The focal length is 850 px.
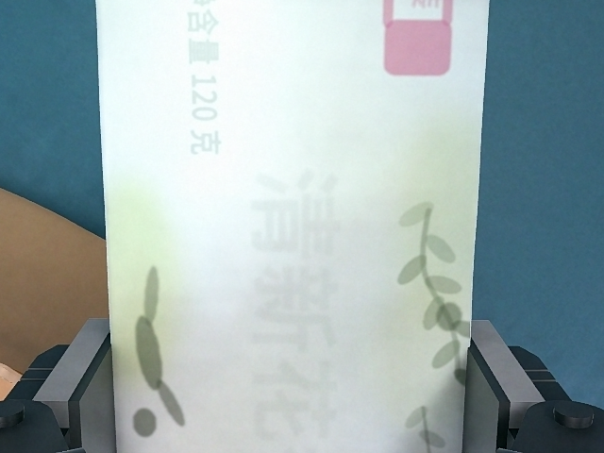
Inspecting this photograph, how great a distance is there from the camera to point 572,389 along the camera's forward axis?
1.408ft

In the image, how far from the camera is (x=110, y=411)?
0.139 meters

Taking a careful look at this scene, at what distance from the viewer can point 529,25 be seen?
38.7 centimetres

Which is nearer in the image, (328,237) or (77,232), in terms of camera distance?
(328,237)

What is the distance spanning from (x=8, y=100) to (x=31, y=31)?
34mm

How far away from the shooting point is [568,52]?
389 mm

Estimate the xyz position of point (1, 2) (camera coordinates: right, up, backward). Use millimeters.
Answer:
(-136, 102, -389)

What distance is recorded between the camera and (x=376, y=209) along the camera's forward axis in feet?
0.437

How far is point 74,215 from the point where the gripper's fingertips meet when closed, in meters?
0.281

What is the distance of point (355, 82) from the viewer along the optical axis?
129 mm

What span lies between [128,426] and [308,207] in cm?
4.8

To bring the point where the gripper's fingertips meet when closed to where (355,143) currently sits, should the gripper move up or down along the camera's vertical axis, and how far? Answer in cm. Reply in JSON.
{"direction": "up", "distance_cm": 3.9}

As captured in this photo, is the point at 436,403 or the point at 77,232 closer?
the point at 436,403

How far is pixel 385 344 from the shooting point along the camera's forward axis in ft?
0.455

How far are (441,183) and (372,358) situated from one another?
0.031 metres

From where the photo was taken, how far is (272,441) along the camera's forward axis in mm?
142

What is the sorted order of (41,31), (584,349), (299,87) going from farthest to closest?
(584,349) → (41,31) → (299,87)

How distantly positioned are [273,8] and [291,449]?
71 mm

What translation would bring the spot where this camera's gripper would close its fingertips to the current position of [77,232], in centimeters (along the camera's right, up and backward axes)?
(-10.3, 2.4, -24.6)

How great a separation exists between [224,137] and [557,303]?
12.71 inches

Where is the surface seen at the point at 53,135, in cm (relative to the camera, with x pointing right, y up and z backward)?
(-11.7, 4.3, -40.3)

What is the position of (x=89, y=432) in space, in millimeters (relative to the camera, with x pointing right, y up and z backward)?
(-31, -30, -124)

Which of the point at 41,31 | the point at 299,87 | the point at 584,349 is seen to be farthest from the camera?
the point at 584,349

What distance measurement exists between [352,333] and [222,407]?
25mm

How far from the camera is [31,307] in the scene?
0.305m

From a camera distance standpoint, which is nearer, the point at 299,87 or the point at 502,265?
the point at 299,87

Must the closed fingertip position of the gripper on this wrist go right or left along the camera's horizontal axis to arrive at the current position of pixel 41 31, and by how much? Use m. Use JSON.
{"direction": "left", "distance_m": 0.117}
